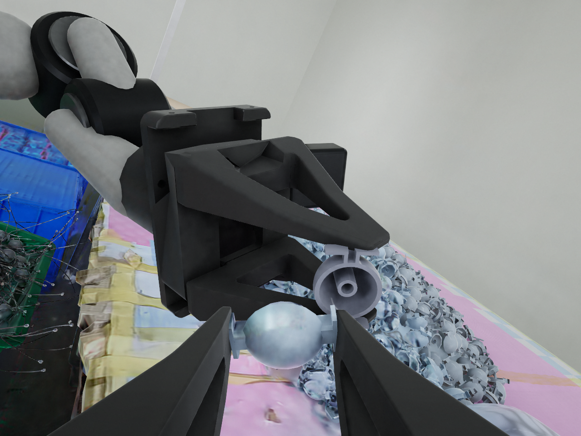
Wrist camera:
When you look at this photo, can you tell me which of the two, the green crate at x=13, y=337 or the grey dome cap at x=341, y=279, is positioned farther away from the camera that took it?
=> the green crate
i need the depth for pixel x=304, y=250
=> 7.5 in
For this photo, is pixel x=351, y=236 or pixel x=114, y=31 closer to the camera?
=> pixel x=351, y=236
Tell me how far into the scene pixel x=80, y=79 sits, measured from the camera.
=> 8.4 in
